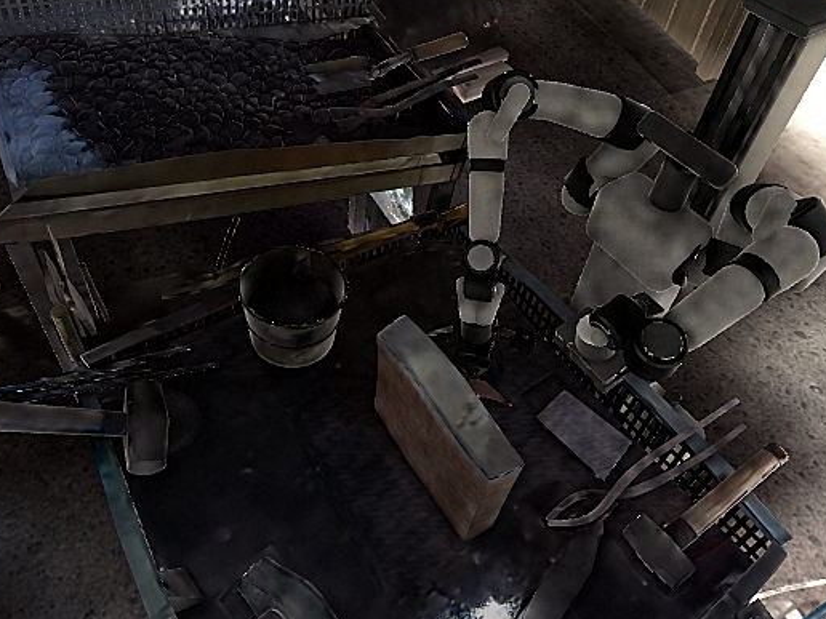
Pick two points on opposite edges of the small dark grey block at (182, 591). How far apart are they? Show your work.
Actual span ≈ 6.0 cm
Opposite edges: (173, 569), (188, 606)
Span in pixels = √((188 - 173)² + (606 - 569)²) = 40 px
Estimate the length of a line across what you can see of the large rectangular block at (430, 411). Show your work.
Actual span ≈ 34.0 cm
Opposite edges: (377, 335), (499, 510)
Span in pixels = √((499 - 377)² + (510 - 335)²) = 213 px
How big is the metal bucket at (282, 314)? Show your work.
Actual span ≈ 23.6 cm
Opposite edges: (292, 246), (292, 367)
Span in pixels = 367 - 246 = 121 px
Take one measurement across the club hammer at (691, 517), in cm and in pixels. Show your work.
Actual span ≈ 26.7 cm
Opposite edges: (645, 564), (755, 454)
Span in pixels = √((755 - 645)² + (564 - 454)²) = 156 px
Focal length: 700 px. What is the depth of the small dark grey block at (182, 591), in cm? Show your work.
Depth = focal length × actual span / span in pixels = 700 × 6.0 / 40 = 105.0 cm
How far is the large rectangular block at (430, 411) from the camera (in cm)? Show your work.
Depth = focal length × actual span / span in pixels = 700 × 34.0 / 213 = 111.7 cm
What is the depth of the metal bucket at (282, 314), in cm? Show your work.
Depth = focal length × actual span / span in pixels = 700 × 23.6 / 121 = 136.5 cm
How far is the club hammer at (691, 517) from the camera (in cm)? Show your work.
Depth = focal length × actual span / span in pixels = 700 × 26.7 / 156 = 119.8 cm
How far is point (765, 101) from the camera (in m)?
1.09
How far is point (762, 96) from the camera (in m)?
1.09
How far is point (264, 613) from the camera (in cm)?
103.1
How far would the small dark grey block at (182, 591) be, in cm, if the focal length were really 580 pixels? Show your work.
Depth = focal length × actual span / span in pixels = 580 × 6.0 / 40 = 87.0 cm
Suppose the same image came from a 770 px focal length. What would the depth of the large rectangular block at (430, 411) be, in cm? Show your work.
Depth = focal length × actual span / span in pixels = 770 × 34.0 / 213 = 122.9 cm
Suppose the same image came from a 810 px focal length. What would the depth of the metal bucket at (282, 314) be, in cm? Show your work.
Depth = focal length × actual span / span in pixels = 810 × 23.6 / 121 = 158.0 cm
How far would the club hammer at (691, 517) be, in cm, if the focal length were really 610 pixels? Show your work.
Depth = focal length × actual span / span in pixels = 610 × 26.7 / 156 = 104.4 cm
